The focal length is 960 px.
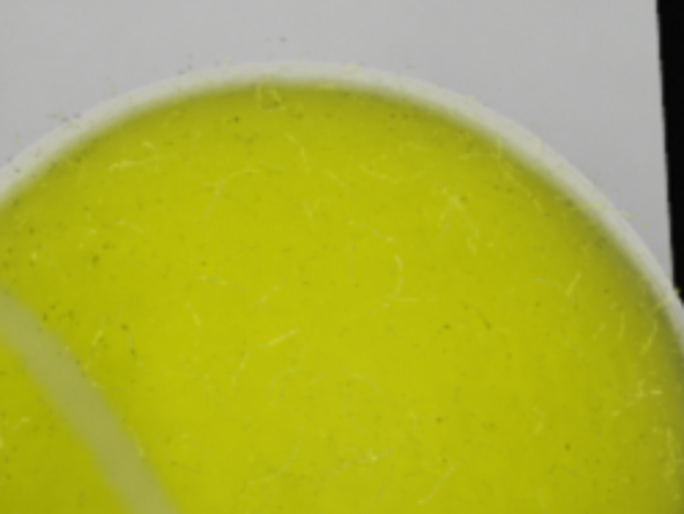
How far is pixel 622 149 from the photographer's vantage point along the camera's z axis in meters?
0.20

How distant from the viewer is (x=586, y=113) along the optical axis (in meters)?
0.20

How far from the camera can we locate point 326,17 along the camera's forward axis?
0.654ft

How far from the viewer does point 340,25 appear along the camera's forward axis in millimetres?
199

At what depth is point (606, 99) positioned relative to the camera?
0.20m

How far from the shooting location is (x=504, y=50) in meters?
0.20

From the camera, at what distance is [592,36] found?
20.0 centimetres
